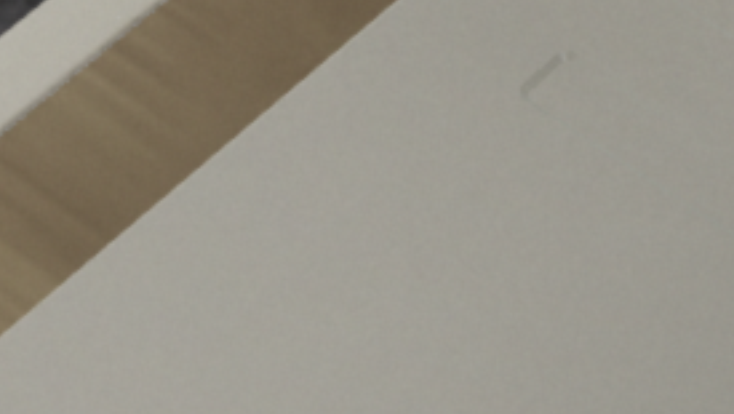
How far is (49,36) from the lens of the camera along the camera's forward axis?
537mm

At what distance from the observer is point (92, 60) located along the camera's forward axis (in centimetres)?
53.6

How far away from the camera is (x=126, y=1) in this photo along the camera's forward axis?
1.775 ft

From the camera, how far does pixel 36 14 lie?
54.0cm
